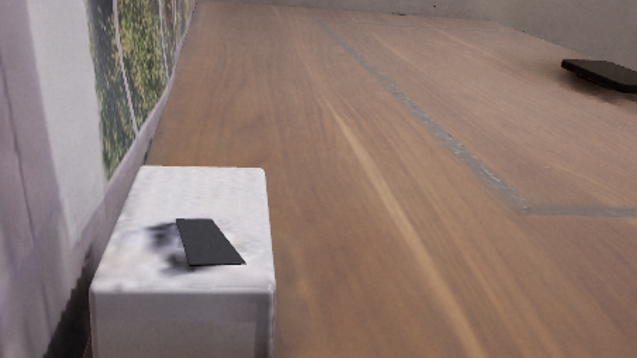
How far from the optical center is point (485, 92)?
87.9cm

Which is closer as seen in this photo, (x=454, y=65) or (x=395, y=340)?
(x=395, y=340)

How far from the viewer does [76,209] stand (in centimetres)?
37.2

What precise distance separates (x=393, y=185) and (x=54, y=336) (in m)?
0.281

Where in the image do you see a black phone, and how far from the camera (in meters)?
(617,75), 0.980 meters

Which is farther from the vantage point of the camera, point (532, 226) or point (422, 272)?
point (532, 226)

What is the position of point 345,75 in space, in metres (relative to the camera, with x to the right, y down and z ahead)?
(0.037, -0.139, 0.907)

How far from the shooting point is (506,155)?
61.8 cm

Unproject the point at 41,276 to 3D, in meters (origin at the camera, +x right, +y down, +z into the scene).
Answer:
(-0.124, 0.044, 0.301)

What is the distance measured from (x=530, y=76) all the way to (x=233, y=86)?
1.566ft

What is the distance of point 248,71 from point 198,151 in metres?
0.346

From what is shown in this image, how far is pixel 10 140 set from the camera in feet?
0.890

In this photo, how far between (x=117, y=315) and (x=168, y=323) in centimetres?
1.9

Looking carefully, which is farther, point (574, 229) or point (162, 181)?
point (574, 229)

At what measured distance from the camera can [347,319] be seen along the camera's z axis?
0.333 metres

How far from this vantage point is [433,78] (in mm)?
940

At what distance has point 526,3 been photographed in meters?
1.735

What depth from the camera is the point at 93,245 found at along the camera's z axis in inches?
15.75
